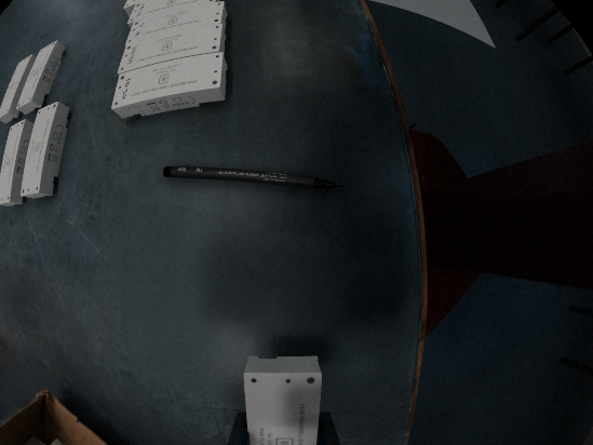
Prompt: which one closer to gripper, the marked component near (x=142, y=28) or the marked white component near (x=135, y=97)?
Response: marked white component

